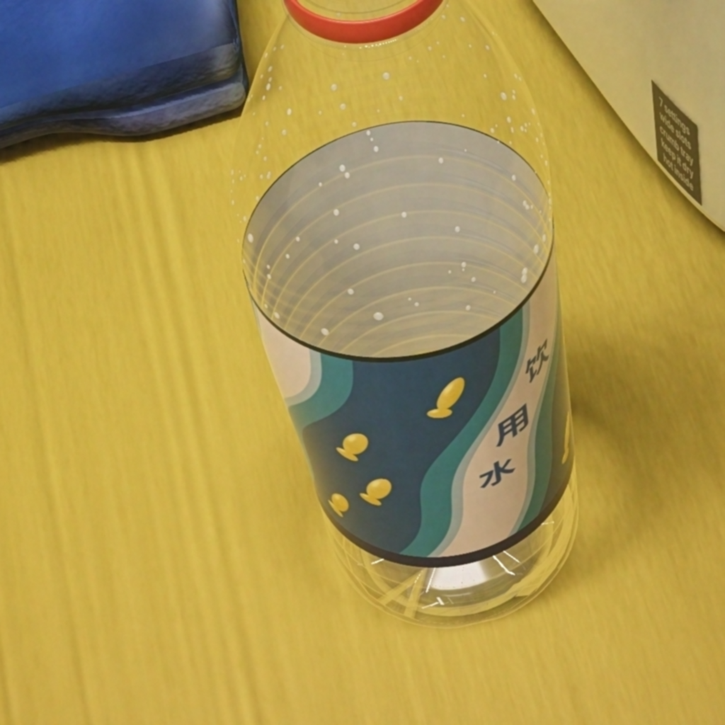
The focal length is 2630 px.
how far apart the water bottle seen at x=336, y=249 and pixel x=592, y=268
Options: 0.41 m | 0.29 m | 0.14 m | 0.20 m
Answer: 0.20 m
does the camera sit more than 0.4 m from the water bottle seen at x=336, y=249
Options: No | Yes
Answer: Yes
What's the distance to pixel x=606, y=11 from the camera position?
Options: 0.67 m | 0.43 m
Answer: 0.67 m
Depth to pixel x=585, y=605, please.
Options: 1.13 m | 0.63 m
Answer: 0.63 m
Roughly how far is pixel x=652, y=73 from pixel x=642, y=272 in the actual scene?
Options: 0.15 m | 0.06 m | 0.09 m
Answer: 0.06 m
